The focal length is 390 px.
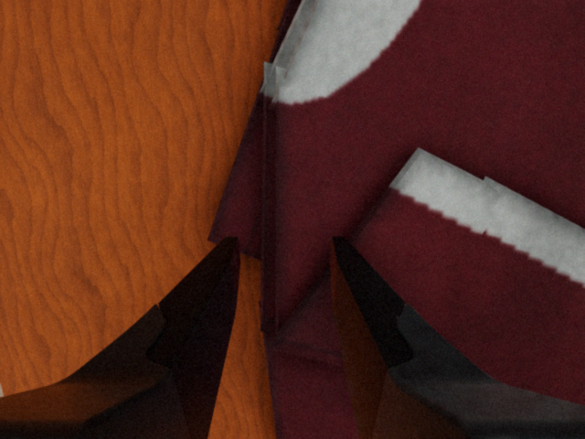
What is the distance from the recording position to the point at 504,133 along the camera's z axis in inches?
4.64

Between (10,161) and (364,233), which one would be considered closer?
(364,233)

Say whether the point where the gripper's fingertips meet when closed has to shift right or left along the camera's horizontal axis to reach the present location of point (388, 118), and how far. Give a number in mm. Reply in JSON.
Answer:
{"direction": "right", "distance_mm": 31}

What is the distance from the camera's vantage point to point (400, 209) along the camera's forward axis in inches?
4.80

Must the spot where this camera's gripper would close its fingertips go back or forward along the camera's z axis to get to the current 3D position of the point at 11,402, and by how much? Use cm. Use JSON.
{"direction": "back", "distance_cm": 6.5}

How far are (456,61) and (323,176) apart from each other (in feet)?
0.165

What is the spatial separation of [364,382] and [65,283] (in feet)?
0.441

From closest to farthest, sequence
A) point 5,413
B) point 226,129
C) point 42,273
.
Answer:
point 5,413 → point 226,129 → point 42,273

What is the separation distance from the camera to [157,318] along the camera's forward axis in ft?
0.250

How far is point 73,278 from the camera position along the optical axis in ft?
0.525

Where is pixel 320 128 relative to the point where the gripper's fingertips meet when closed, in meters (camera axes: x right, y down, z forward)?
(0.011, -0.037, 0.005)

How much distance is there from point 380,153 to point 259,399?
0.118 m

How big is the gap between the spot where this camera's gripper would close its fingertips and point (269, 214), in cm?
2.2

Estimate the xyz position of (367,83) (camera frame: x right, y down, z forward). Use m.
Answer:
(0.022, -0.040, 0.116)

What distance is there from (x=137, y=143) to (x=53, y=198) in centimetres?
4.1

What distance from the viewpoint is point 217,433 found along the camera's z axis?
17.7 cm

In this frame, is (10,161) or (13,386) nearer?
(10,161)

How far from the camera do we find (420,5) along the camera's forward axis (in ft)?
0.361

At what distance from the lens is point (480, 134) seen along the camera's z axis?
0.118 m

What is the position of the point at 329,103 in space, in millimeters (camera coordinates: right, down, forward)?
(11, -35, 118)

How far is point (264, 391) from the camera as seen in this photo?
6.67 inches

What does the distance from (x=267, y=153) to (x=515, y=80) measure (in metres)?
0.076

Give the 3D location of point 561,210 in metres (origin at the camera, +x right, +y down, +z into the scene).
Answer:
(0.084, -0.003, 0.123)

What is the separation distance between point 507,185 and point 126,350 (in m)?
0.115

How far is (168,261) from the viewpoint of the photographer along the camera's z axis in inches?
6.12

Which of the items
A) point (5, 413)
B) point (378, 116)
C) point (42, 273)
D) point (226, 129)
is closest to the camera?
point (5, 413)

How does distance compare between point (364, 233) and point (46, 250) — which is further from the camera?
point (46, 250)
